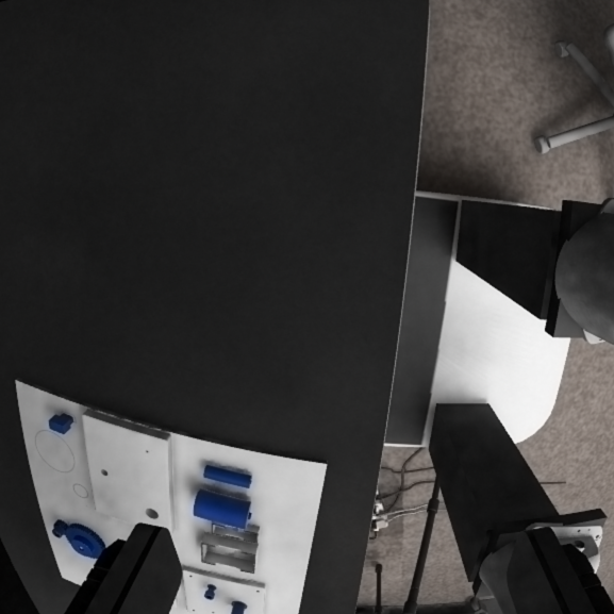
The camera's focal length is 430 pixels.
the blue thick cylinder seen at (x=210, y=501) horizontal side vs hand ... left
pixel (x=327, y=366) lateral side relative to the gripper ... left
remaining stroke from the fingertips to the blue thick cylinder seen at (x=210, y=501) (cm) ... 26
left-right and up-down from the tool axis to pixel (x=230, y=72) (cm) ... left 11, up 19
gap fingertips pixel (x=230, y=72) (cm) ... 37
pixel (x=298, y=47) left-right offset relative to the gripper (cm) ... left 5
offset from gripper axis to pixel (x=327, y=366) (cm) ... left 2, down 9
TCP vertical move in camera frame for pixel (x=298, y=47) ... up
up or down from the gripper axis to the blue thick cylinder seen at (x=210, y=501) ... down
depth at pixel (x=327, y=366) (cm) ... 40
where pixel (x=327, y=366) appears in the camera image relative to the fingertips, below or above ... above
